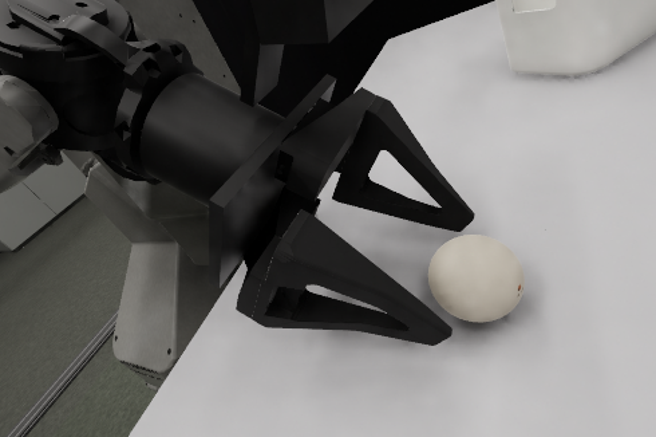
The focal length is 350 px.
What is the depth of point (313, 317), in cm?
15.2
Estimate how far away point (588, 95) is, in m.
0.261
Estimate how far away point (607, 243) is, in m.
0.169
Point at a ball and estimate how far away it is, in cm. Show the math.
Location: (479, 266)
Edges: (476, 234), (476, 321)
Size in the image = 321 - 234 = 87 px
Real size ~ 3.8 cm
Distance = focal length * real size / size in the image = 350 * 3.8 / 87 = 15.3 cm
